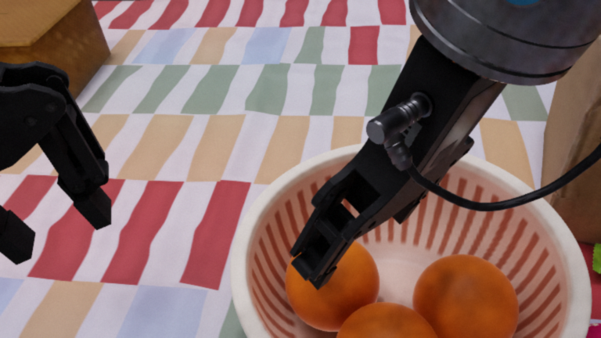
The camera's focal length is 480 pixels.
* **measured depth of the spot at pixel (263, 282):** 29.8 centimetres
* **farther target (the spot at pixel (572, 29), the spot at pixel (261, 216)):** the spot at pixel (261, 216)
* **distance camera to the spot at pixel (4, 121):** 18.5 centimetres
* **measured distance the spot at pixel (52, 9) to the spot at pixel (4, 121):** 44.4 centimetres
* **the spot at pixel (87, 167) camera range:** 21.1 centimetres
